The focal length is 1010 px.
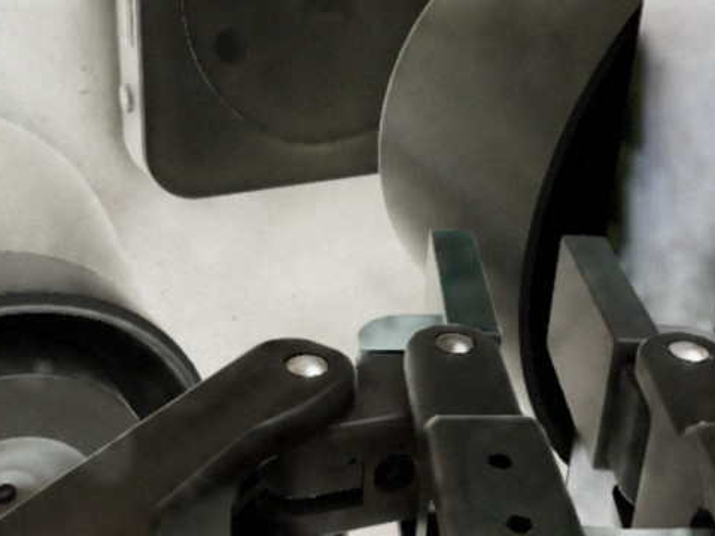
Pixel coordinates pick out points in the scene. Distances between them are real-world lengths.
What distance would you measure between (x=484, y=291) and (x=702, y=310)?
4.7 centimetres

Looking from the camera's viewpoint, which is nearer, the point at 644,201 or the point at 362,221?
the point at 644,201

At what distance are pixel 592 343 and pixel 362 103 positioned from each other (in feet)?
1.093

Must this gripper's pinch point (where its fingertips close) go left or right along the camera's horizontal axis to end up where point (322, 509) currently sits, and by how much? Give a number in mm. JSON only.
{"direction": "left", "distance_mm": 30}

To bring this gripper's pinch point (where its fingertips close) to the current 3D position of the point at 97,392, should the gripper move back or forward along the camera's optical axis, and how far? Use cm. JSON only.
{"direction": "forward", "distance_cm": 12.1}

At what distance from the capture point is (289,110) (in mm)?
447

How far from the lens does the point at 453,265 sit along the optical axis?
0.496 ft

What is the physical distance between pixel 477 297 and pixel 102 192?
0.348m

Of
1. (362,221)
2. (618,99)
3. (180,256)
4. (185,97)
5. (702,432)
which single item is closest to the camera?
(702,432)

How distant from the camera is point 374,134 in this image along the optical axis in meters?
0.471

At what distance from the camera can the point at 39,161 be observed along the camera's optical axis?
0.382 m

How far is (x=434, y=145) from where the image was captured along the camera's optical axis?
8.59 inches

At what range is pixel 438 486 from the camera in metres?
0.094

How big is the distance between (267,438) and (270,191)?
1.319 feet

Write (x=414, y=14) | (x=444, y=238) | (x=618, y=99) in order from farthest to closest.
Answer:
(x=414, y=14) > (x=618, y=99) > (x=444, y=238)

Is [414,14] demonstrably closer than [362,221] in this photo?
Yes

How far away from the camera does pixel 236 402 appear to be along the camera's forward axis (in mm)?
110

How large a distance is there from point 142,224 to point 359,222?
0.119 m

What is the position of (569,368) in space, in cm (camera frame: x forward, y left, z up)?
(15.7, -3.3, -1.6)

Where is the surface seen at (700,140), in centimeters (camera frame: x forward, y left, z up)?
(16.4, -5.5, 2.1)

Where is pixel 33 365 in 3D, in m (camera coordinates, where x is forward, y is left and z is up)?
(0.285, 0.091, -0.027)

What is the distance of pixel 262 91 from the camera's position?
437 mm

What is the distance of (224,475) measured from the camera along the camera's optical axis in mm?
102

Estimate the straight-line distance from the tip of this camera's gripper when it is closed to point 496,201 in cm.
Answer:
2.6

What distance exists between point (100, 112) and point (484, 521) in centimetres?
39.0

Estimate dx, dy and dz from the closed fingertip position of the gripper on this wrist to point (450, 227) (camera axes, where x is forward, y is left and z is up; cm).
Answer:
(4.1, 0.6, 1.2)

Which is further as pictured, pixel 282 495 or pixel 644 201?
pixel 644 201
